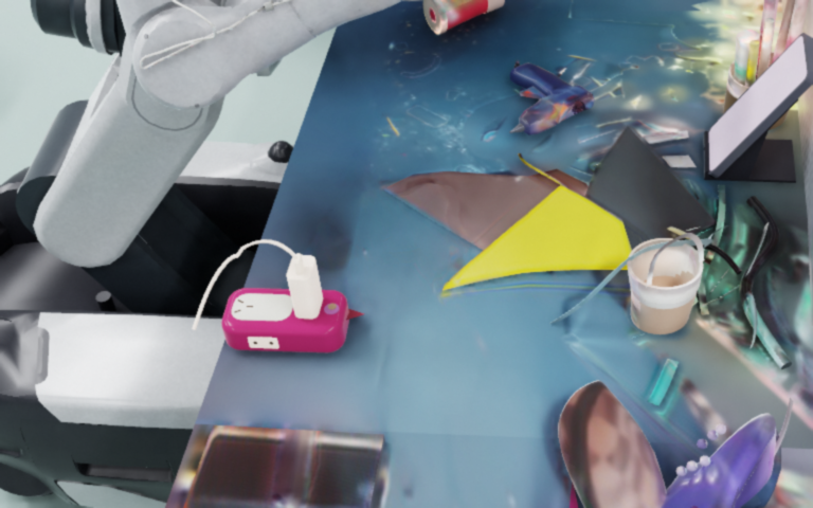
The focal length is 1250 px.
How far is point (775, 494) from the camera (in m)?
1.073
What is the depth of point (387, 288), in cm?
129.3
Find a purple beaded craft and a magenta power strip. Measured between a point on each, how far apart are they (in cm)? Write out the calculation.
Purple beaded craft: at (719, 475), depth ~ 100.2 cm
Magenta power strip: at (249, 307), depth ~ 124.1 cm
Difference across the image ~ 42.4 cm
Depth difference = 124.1 - 100.2 = 23.9 cm
Total distance = sqrt(difference across the image**2 + depth difference**2) = sqrt(42.4**2 + 23.9**2) = 48.7 cm
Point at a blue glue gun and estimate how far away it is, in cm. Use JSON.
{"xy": [557, 105], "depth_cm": 144.9}
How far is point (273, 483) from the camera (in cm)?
111.7
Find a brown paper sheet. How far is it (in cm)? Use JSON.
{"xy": [467, 197], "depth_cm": 138.0}
